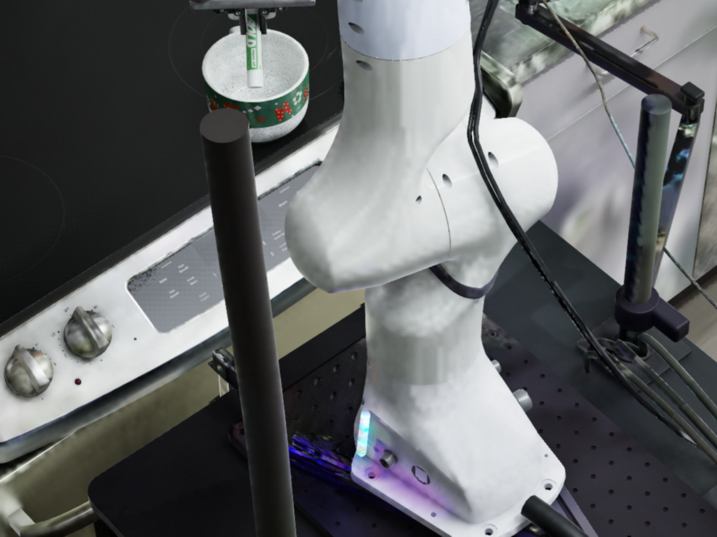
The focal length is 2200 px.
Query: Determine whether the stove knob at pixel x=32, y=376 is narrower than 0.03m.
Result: no
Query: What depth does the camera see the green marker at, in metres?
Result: Depth: 2.47m.
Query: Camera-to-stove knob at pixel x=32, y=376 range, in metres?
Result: Estimated at 2.31m.
